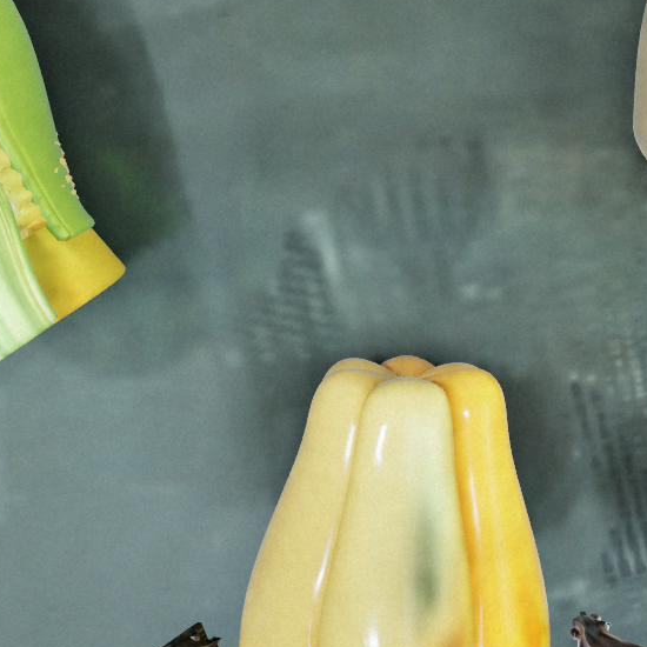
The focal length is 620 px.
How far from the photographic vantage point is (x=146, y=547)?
0.145 metres

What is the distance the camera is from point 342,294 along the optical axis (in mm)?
119

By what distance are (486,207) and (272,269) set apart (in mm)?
42

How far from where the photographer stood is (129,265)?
4.92 inches

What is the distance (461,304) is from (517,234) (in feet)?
0.055

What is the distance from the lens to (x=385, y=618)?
0.086 m

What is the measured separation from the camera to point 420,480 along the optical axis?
9.1 cm

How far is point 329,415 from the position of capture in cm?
9.7

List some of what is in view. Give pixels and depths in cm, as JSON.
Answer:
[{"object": "bell pepper", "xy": [374, 591], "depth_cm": 8.7}]

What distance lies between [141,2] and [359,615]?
0.103 m

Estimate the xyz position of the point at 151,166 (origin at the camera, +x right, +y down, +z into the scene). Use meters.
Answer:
(-0.029, -0.029, 0.118)

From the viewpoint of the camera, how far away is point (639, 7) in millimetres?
93

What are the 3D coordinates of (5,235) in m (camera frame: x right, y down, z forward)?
(-0.041, -0.013, 0.092)

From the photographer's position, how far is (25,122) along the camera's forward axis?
9.5 cm

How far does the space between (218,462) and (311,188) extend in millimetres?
60
